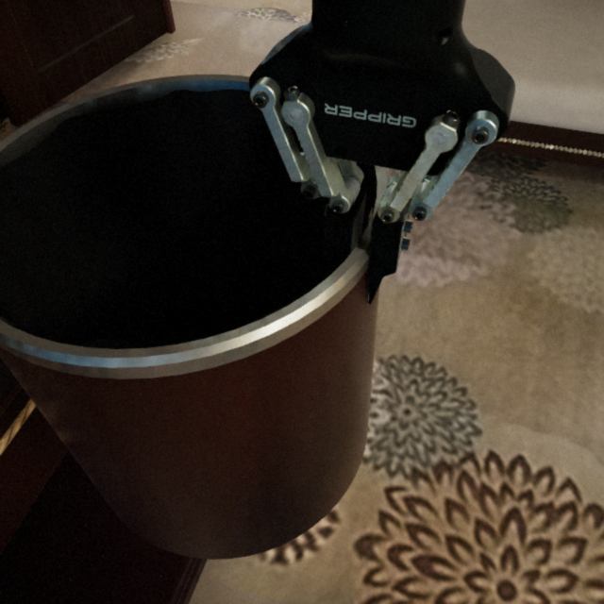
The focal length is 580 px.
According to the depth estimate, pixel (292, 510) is 0.371 meters from the camera.
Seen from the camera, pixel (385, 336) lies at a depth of 1.531 meters.
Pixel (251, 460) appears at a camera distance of 0.303 meters.
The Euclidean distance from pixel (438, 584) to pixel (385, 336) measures 0.608 meters.
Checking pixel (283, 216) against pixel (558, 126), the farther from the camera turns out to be pixel (558, 126).
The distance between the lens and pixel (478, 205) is 1.857 meters.
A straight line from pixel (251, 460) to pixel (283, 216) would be 0.182 meters long.
